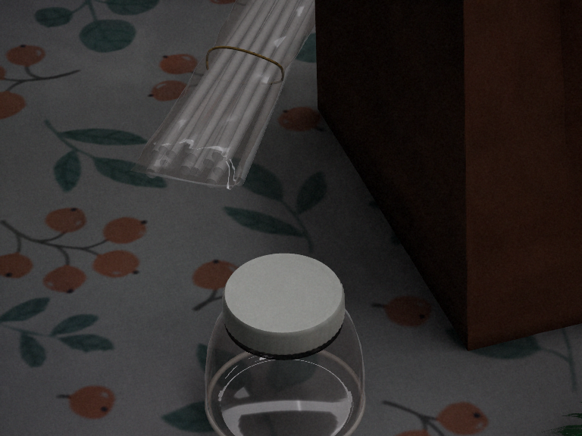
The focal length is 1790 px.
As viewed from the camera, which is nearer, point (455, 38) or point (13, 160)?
point (455, 38)

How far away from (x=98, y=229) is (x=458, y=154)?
0.232 m

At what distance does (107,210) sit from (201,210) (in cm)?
5.0

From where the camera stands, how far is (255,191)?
0.961m

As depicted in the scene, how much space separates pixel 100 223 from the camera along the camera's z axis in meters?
0.942

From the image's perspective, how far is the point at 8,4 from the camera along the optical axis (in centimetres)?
110.3

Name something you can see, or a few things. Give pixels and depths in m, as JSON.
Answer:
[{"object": "white straws", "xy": [239, 86], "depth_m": 0.995}]

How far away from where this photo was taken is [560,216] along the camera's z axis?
0.833 m

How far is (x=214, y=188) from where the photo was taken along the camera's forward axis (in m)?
0.963

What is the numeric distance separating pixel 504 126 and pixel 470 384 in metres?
0.137

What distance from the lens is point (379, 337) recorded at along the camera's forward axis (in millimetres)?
873

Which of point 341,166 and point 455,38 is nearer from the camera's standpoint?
point 455,38

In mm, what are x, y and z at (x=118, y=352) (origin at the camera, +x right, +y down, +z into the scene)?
(-84, 65, 867)

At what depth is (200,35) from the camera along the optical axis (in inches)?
42.29

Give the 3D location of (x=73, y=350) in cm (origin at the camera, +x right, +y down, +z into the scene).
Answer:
(-10.6, 6.5, 86.8)

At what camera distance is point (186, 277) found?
90.8 cm

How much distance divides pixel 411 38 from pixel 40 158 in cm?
26.1

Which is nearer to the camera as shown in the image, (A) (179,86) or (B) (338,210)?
(B) (338,210)
